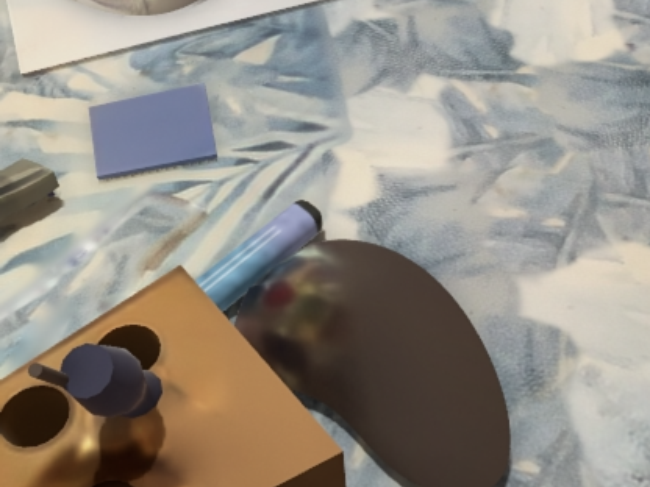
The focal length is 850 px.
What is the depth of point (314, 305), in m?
0.370
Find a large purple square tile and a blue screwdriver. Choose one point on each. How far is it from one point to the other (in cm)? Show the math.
Large purple square tile: at (121, 144), depth ≈ 44.1 cm
Blue screwdriver: at (114, 373), depth ≈ 23.9 cm
Offset in the image plane ≈ 11.7 cm
Depth offset = 44.1 - 23.9 = 20.2 cm
Straight-line distance = √(offset in the image plane² + depth offset²) = √(11.7² + 20.2²) = 23.3 cm
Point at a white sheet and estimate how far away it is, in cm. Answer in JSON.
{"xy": [58, 39], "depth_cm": 48.9}
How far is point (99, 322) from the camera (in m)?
0.298
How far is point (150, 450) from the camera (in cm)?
27.1
